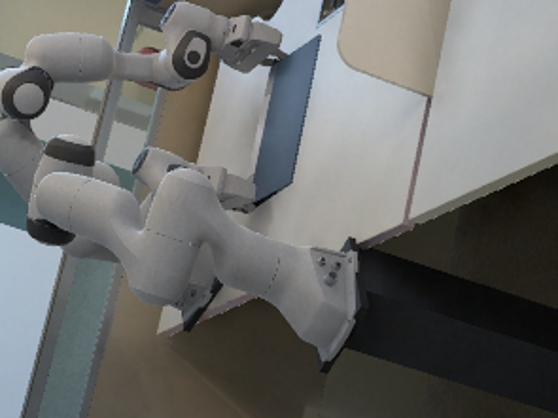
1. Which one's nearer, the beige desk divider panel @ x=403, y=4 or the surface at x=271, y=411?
The beige desk divider panel @ x=403, y=4.
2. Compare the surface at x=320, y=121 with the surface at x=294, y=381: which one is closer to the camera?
The surface at x=320, y=121.
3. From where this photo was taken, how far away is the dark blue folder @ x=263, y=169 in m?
4.04 m.
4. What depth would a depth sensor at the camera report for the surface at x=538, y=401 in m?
3.54 m.
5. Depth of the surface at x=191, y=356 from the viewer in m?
4.52 m.
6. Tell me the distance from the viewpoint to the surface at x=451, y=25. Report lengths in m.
3.32 m.
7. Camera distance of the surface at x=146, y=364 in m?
4.47 m.
